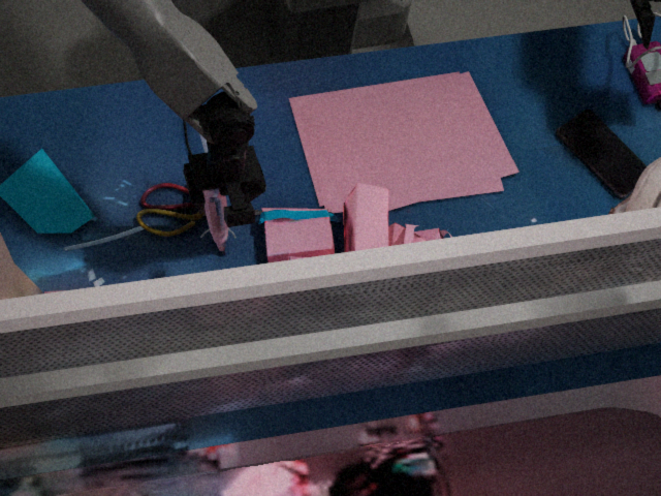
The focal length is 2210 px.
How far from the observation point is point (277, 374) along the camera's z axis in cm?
325.0

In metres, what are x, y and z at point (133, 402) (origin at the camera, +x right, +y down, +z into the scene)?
(-0.287, 0.225, 3.229)

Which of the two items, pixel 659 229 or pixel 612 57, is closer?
pixel 659 229

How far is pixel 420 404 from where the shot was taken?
3.390 m

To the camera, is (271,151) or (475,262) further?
(271,151)

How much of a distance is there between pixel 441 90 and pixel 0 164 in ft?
2.416

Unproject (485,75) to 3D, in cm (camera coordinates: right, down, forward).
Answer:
(26.0, -28.8, 370.4)

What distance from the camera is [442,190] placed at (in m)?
3.576

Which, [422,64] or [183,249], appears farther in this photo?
[422,64]

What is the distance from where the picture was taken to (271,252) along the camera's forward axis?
345.6 cm

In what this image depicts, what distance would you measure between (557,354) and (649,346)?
6.20 inches

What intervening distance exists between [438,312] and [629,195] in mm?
497

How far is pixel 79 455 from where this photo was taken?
328.6 cm

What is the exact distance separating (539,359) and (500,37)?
614mm

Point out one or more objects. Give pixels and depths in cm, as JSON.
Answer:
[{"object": "scissors", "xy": [157, 208], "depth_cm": 349.8}, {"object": "perforated metal screen", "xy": [72, 379], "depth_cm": 305.0}, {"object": "teal paper sheet", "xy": [42, 192], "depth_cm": 349.6}, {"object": "black phone", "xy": [588, 137], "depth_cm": 365.3}, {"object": "pink paper sheet", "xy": [420, 141], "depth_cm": 361.8}]

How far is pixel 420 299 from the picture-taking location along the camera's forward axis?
3.104 metres

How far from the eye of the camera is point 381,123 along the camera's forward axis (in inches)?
142.79

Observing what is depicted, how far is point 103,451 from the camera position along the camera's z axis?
10.807ft
